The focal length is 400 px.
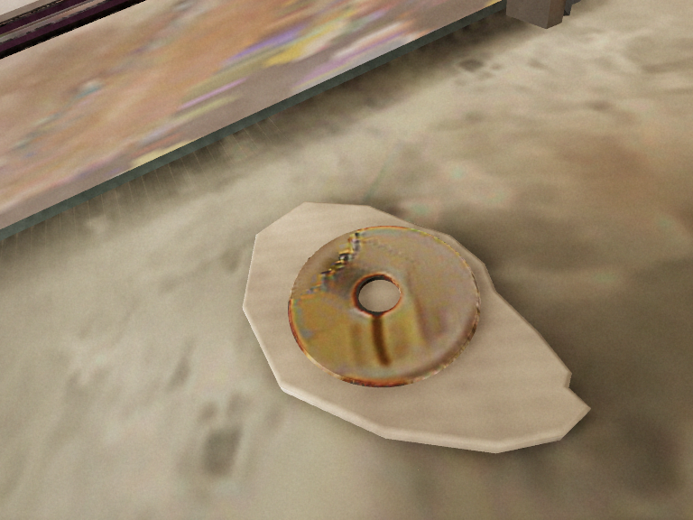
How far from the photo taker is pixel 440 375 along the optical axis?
133mm

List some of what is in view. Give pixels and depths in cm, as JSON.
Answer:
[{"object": "beige irregular slab", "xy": [510, 393], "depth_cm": 12.7}, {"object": "yellow small disc", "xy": [340, 321], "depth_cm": 14.8}]

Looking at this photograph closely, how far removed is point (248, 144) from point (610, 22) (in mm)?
237

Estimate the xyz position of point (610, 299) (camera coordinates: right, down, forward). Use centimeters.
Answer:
(9.2, 1.4, 15.1)

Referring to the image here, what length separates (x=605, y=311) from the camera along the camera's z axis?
0.149 meters

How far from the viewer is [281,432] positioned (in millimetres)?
137

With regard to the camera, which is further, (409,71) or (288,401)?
(409,71)

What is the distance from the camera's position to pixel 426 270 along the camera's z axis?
157mm

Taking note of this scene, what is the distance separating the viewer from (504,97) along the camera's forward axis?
0.771 ft

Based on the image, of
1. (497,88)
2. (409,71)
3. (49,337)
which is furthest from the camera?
(409,71)

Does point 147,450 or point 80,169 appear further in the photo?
point 80,169

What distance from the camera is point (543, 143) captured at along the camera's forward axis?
206 millimetres

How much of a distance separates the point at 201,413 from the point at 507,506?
0.102 metres

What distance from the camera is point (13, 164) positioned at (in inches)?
6.93

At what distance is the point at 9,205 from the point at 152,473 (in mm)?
145

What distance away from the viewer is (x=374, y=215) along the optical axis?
0.596 feet

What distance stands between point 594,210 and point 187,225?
190mm

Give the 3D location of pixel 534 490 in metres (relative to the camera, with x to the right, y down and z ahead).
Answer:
(0.052, 0.065, 0.118)
